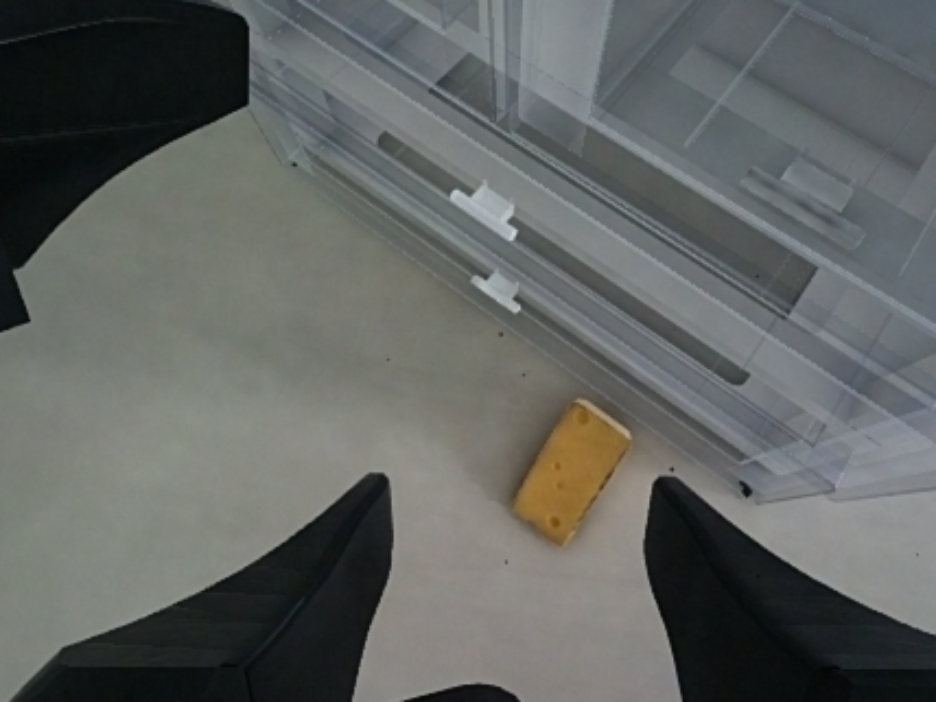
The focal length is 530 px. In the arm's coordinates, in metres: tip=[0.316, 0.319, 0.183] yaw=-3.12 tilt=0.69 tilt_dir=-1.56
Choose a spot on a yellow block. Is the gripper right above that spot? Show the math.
Yellow block: at (578, 449)
Spot straight below the gripper: (510, 529)
Error right in the image ≈ 0.031 m
Error up in the image ≈ 0.035 m
Image right, in the arm's axes = (cos(yaw), sin(yaw)) = (cos(-3.12), sin(-3.12)) = (-1.000, -0.022)
Image up, in the arm's axes = (-sin(yaw), cos(yaw)) = (0.022, -1.000)
Move = error right · image right + error up · image up = 0.031 · (-1.000, -0.022) + 0.035 · (0.022, -1.000) = (-0.030, -0.036) m
New position = tip + move = (0.316, 0.319) + (-0.030, -0.036) = (0.286, 0.283) m
Length of the move = √((-0.030)² + (-0.036)²) = 0.047 m
Lined up (within 0.02 m)? 0.047 ≥ 0.02, so no
